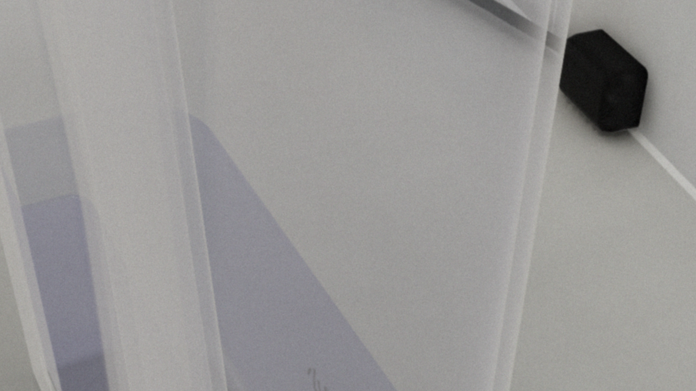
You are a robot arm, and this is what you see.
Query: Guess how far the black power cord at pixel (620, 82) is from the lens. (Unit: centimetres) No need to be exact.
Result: 49 cm.
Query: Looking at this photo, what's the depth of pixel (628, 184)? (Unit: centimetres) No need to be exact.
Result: 48 cm.
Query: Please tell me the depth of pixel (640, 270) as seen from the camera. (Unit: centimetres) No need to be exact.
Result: 44 cm.
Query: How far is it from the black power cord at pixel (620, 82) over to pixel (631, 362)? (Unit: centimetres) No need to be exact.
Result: 13 cm.
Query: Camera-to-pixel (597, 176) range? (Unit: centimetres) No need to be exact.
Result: 49 cm.
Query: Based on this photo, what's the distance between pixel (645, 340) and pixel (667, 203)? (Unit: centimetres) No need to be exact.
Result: 8 cm.
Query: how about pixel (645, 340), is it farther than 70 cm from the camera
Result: No.
